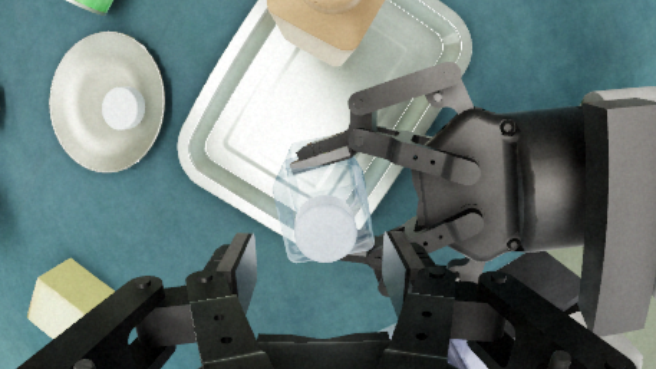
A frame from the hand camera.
Input: Estimate how much forward motion is left before the fingertips come level with the round plate at (102,68). Reply in plain English.
Output: Estimated 193 millimeters.
Input: Give me the in-plane correction for aiming the gripper at the round plate at (102,68). Reply in plain English.
Output: About 205 millimeters to the left and 96 millimeters up.
Input: In 3D, how far are the fingertips from the surface at (454,150)? Reply in plain English.
Output: 86 millimeters, roughly.
Input: How far is it from the fingertips to the surface at (144,69)? Reply in plain English.
Output: Around 262 millimeters to the surface at (144,69).
